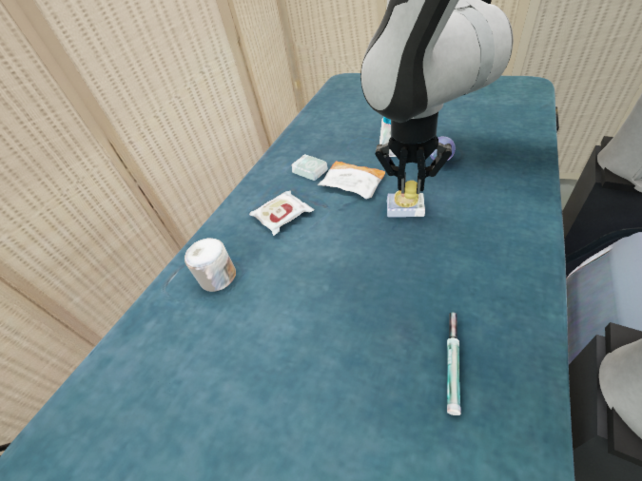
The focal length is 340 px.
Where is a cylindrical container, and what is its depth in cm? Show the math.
Pixel: (224, 273)
Edge pixels: (195, 276), (231, 258)
Size in the image = sqrt((231 - 195)^2 + (276 - 258)^2) = 40 px
Actual size ≈ 6.9 cm
Depth = focal length * actual size / size in the image = 340 * 6.9 / 40 = 58.6 cm
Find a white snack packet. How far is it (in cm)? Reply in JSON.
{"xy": [286, 209], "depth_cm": 71.9}
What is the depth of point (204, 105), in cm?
124.7
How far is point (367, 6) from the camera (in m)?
1.35
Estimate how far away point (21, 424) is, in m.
1.09
